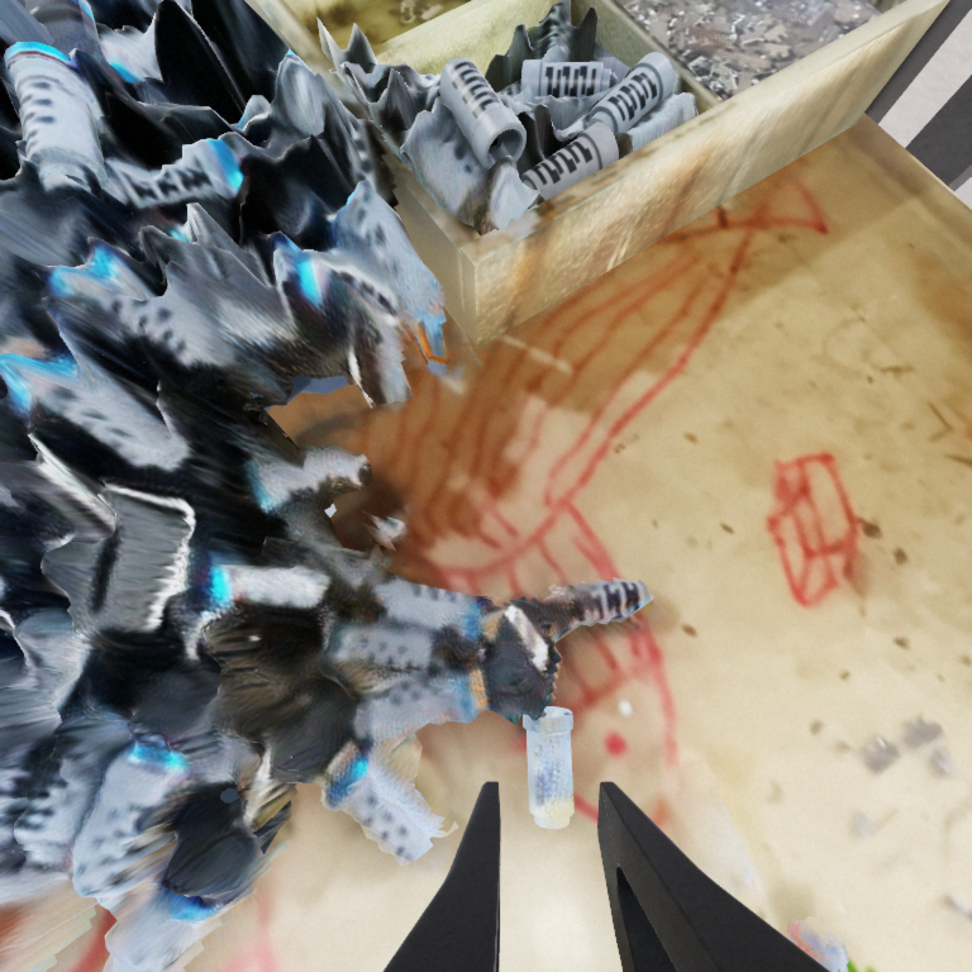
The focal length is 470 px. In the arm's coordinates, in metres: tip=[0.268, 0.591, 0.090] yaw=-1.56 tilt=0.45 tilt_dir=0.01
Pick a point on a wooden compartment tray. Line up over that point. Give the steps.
Wooden compartment tray: at (614, 229)
Going straight down, the gripper lands at: (541, 785)
Gap right in the picture ~ 0.028 m
Gap up in the picture ~ 0.158 m
Picture right, in the arm's axes = (cos(yaw), sin(yaw)) = (cos(-1.56), sin(-1.56)) = (0.011, -1.000)
Picture up, in the arm's axes = (-sin(yaw), cos(yaw)) = (1.000, 0.011)
Move = gap right * picture right + gap up * picture up = 0.028 * (0.011, -1.000) + 0.158 * (1.000, 0.011) = (0.158, -0.026) m
Target = tip + move = (0.268, 0.591) + (0.158, -0.026) = (0.426, 0.565) m
Length of the move = sqrt(0.158**2 + (-0.026)**2) = 0.160 m
Lined up to begin with (within 0.02 m)? 0.160 >= 0.02, so no
